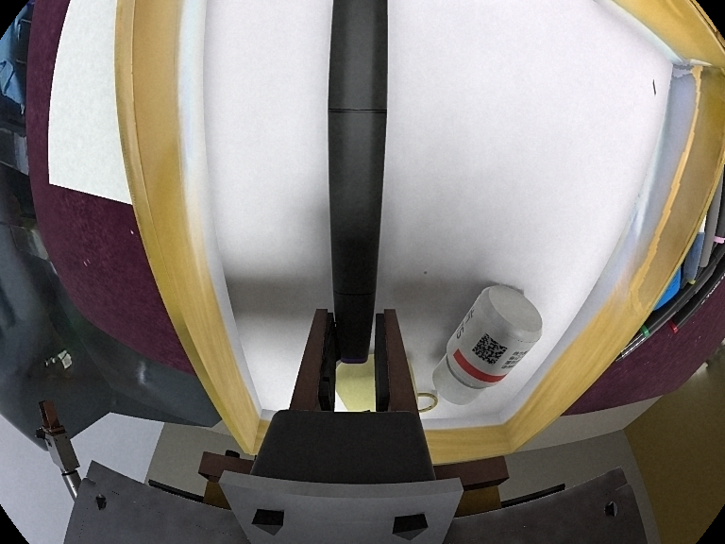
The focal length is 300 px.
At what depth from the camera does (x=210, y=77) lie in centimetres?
8.3

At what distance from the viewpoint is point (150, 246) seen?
0.258 feet

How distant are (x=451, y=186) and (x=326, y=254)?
0.061m

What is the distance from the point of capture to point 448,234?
0.403 ft

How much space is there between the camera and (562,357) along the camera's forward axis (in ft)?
0.534

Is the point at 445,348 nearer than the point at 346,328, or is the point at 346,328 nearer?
the point at 346,328

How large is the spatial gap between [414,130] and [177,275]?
0.100m

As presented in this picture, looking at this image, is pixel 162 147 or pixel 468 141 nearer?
pixel 162 147

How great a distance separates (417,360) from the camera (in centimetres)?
17.4

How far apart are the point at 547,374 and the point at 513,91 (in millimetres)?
182

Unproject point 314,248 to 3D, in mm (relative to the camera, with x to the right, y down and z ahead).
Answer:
(-21, -10, 128)

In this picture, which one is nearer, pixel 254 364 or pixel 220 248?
pixel 220 248

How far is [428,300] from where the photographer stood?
145 millimetres

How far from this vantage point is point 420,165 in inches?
4.16

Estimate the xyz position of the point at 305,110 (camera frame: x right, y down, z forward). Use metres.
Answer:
(-0.020, -0.057, 0.093)

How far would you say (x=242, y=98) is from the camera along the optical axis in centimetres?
8.9

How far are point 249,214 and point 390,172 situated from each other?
61 millimetres
